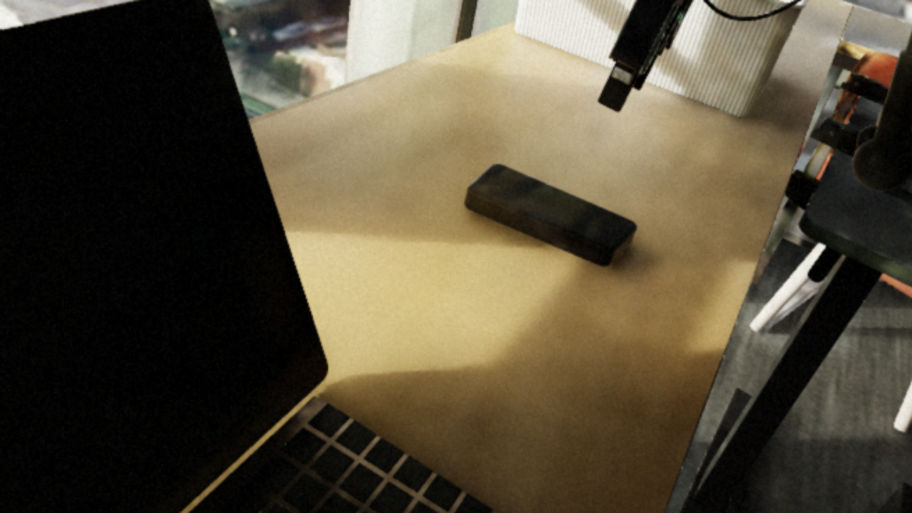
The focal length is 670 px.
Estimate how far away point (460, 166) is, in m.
0.628
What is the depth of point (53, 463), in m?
0.260
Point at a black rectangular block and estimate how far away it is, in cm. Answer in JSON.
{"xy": [498, 198], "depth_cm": 55.8}
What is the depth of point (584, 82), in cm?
88.2
